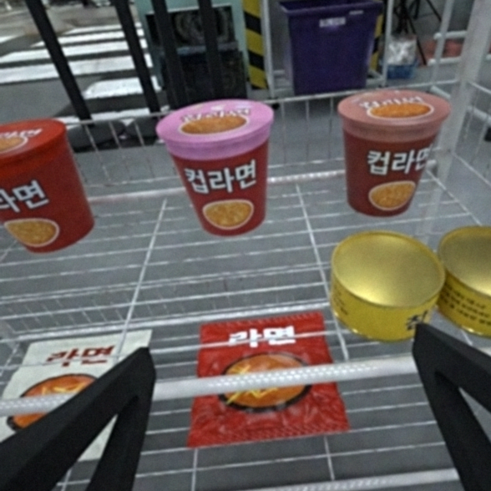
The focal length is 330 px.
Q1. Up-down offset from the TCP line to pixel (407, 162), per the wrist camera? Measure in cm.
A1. Up 1.8 cm

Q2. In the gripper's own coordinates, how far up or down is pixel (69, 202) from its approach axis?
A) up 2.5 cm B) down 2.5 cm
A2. B) down 2.5 cm

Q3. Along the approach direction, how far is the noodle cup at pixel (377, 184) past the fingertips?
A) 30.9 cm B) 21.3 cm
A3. B) 21.3 cm

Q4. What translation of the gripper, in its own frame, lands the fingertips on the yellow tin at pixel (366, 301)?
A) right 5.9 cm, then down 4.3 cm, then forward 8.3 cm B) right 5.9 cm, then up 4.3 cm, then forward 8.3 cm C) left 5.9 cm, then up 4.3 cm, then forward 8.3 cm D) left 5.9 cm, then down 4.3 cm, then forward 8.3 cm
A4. A) right 5.9 cm, then down 4.3 cm, then forward 8.3 cm

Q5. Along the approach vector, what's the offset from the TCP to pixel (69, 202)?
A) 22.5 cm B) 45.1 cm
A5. A) 22.5 cm

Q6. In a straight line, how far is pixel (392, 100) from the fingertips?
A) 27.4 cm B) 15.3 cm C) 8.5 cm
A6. A) 27.4 cm

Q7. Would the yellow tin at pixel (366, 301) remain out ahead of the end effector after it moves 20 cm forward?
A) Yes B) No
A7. B) No

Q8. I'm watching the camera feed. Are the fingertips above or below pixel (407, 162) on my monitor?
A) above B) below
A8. B) below

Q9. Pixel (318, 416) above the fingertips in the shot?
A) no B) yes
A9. A) no

